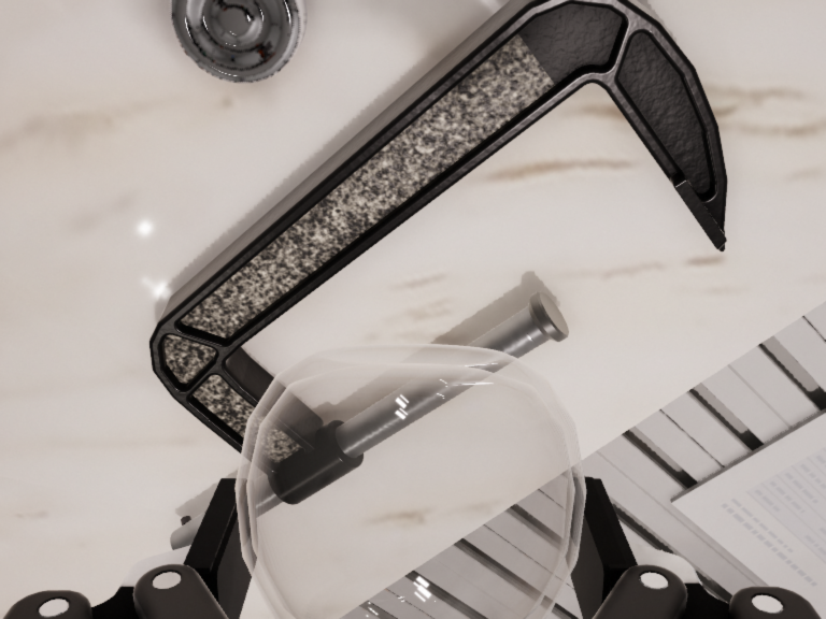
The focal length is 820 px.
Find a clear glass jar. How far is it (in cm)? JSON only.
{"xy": [333, 466], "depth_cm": 14.9}
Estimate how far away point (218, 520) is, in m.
0.172
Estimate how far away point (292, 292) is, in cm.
37.4
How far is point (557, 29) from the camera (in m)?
0.310
